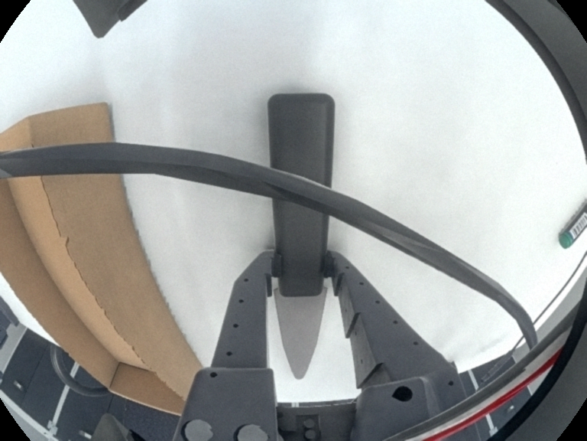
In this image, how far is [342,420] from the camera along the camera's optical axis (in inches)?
1.37

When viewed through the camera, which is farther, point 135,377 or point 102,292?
point 135,377

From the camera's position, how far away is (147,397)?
0.518 ft

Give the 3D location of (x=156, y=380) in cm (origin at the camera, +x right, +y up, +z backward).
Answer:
(-14.3, -16.7, -17.7)

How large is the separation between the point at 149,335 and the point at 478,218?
0.183 meters

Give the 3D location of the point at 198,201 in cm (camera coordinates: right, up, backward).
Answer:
(-3.9, 0.8, -9.2)

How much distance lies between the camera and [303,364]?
164 millimetres

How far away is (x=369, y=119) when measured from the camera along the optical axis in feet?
0.253

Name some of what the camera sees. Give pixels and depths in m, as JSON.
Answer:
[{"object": "marker", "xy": [560, 241], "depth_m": 0.114}, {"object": "knife", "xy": [306, 252], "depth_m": 0.095}]

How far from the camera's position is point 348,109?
7.5 centimetres

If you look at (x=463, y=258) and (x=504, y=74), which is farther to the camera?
(x=463, y=258)

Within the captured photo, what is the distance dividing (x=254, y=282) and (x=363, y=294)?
0.125 ft

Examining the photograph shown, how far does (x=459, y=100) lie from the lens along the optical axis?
0.233 feet

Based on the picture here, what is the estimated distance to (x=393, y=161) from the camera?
0.281ft

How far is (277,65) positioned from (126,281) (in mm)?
103

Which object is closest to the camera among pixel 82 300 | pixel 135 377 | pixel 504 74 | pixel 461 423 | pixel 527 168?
pixel 461 423

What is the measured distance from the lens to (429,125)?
0.254ft

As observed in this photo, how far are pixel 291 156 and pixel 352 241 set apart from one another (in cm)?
5.1
